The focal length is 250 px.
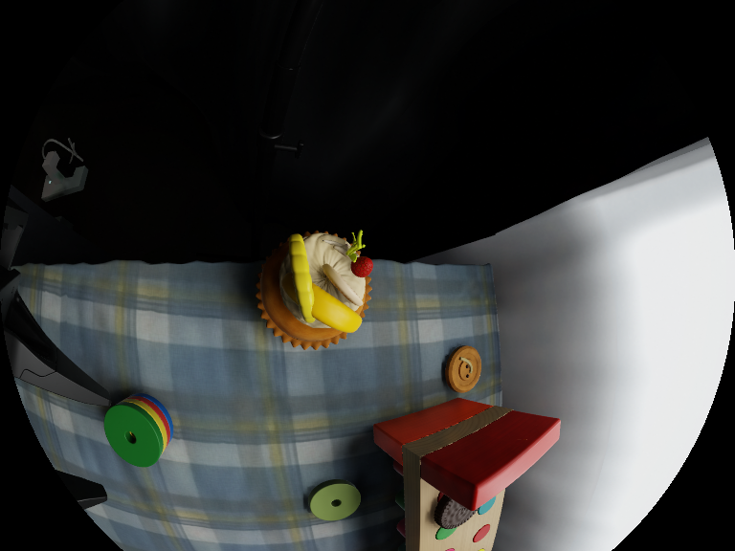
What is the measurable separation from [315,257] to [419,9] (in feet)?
1.126

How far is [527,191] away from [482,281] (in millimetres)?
216

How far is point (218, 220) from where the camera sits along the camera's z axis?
82.8 cm

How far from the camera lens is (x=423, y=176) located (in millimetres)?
506

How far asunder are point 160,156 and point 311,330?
1.179 metres

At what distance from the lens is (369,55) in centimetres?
25.1

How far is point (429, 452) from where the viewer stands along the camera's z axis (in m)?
0.122

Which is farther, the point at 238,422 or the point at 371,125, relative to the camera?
the point at 371,125

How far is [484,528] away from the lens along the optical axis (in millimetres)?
127

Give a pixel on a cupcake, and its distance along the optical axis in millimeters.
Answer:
(298, 297), 106 millimeters

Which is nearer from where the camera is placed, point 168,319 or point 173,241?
point 168,319

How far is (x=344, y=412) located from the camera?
17.1cm

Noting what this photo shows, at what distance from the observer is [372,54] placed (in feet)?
0.818

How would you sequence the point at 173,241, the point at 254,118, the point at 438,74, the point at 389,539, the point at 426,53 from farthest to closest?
the point at 173,241 > the point at 254,118 > the point at 438,74 > the point at 426,53 > the point at 389,539

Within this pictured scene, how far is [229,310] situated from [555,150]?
0.455 m

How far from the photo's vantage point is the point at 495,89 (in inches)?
11.11

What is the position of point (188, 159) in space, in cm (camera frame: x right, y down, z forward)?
(-75.2, -48.7, 79.9)

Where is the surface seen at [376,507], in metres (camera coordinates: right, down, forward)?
(0.008, 0.209, 0.161)

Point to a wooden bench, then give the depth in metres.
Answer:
(456,434), 0.140 metres
